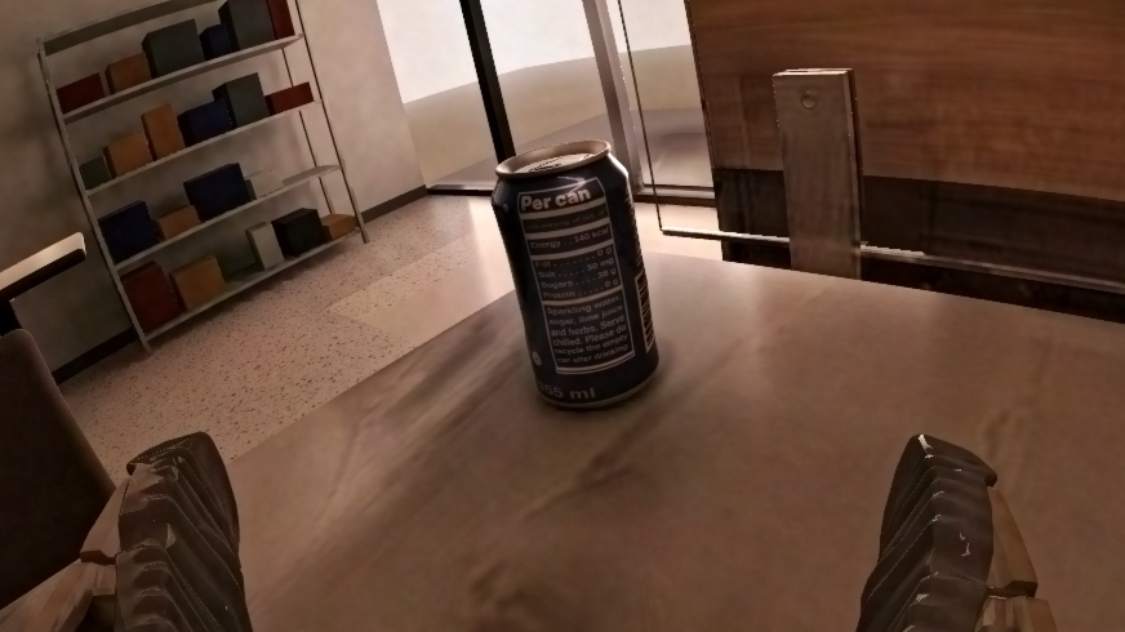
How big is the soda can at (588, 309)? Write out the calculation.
Physical span ≈ 13.0 cm
Edge pixels: (548, 145), (612, 402)
Apparent span = √((612 − 548)² + (402 − 145)²) = 265 px
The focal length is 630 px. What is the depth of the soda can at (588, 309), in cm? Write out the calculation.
Depth = focal length × physical span ÷ apparent span = 630 × 13.0 ÷ 265 = 30.9 cm
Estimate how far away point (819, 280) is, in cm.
37.9
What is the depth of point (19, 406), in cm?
54.7
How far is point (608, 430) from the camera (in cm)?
28.9
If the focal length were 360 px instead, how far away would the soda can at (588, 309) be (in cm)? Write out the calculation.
Depth = focal length × physical span ÷ apparent span = 360 × 13.0 ÷ 265 = 17.7 cm
